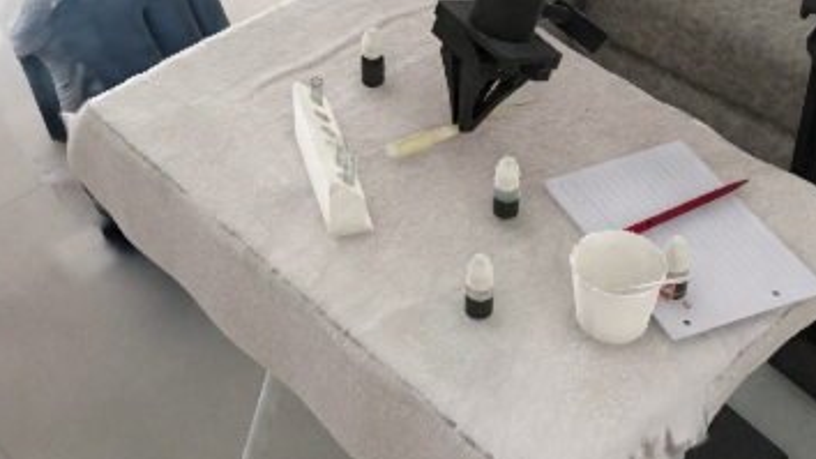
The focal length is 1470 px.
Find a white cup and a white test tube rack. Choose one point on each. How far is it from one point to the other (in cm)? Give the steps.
White cup: at (641, 257), depth ≈ 111.1 cm
White test tube rack: at (333, 190), depth ≈ 118.4 cm
Difference across the image ≈ 23.2 cm
Depth difference = 118.4 − 111.1 = 7.3 cm
Distance = √(difference across the image² + depth difference²) = √(23.2² + 7.3²) = 24.3 cm
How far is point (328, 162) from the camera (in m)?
1.199
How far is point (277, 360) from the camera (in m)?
1.253
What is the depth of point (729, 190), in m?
1.214
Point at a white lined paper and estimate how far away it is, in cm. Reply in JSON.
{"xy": [720, 238], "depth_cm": 117.8}
